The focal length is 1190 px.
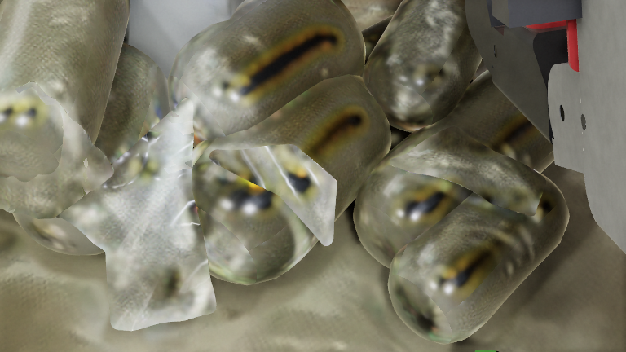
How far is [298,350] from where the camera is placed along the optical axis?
0.681 m

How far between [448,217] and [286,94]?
113 millimetres

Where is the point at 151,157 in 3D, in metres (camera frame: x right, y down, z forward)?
(-0.087, -0.010, 0.637)

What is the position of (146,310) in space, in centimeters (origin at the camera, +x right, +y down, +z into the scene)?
(-9.2, 7.4, 65.6)

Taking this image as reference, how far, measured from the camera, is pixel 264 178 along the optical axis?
643mm

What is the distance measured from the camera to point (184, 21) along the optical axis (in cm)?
69.0

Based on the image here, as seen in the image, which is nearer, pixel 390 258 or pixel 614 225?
pixel 614 225

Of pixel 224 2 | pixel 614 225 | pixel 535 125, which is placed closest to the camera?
pixel 614 225

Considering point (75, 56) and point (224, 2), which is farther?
point (224, 2)

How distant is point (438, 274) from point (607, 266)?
0.419ft

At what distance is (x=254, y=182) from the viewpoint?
0.642m

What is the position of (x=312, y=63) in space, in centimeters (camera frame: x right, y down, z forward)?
(0.0, -6.3, 67.3)

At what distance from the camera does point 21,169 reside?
0.611 metres

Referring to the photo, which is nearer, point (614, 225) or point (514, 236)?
point (614, 225)

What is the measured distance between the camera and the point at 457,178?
0.646 metres

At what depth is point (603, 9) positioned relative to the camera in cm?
34.5

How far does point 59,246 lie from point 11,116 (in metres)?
0.115

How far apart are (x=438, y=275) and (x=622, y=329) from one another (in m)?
0.124

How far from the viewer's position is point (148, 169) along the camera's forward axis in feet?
2.087

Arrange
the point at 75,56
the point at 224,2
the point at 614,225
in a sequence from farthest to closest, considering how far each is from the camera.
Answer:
the point at 224,2
the point at 75,56
the point at 614,225

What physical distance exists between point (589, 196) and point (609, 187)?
0.075ft

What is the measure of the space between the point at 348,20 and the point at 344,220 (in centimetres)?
12.4

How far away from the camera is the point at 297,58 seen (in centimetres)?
66.9
